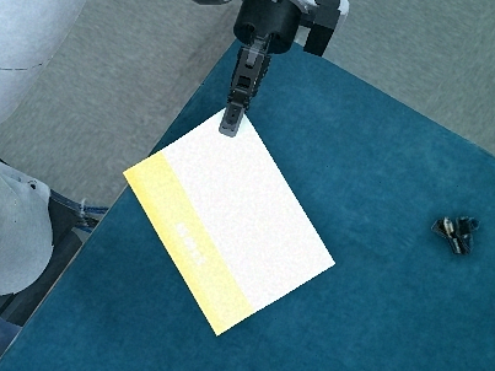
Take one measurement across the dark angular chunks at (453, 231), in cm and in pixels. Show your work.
Actual size ~ 5.2 cm
Edge pixels: (432, 226), (472, 237)
Size in pixels = sqrt((472 - 432)**2 + (237 - 226)**2) = 41 px
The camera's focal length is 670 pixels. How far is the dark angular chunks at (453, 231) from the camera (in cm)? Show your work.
Depth = focal length * actual size / size in pixels = 670 * 5.2 / 41 = 85.0 cm
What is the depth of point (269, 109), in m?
0.941
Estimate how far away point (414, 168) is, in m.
0.912
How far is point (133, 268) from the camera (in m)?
0.871
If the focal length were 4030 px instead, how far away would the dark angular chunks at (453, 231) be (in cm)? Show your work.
Depth = focal length * actual size / size in pixels = 4030 * 5.2 / 41 = 511.1 cm
